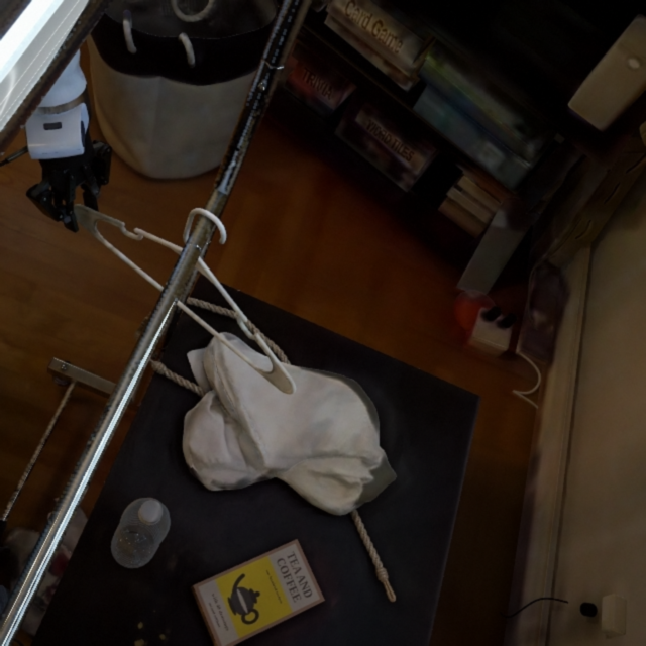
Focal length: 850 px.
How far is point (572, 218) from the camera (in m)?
2.15
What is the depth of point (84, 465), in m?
0.86
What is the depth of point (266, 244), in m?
2.10
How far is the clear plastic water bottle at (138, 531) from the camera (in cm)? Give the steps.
Physical size ≈ 5.9 cm
Opposite edges: (120, 522), (160, 543)
Apparent size = √((160 − 120)² + (543 − 522)²) = 45 px
Depth = focal length × physical size / apparent size = 850 × 5.9 / 45 = 111.4 cm
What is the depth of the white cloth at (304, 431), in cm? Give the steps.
Physical size ≈ 30.8 cm
Opposite edges: (191, 409), (379, 446)
Apparent size = √((379 − 191)² + (446 − 409)²) = 192 px
Depth = focal length × physical size / apparent size = 850 × 30.8 / 192 = 136.4 cm
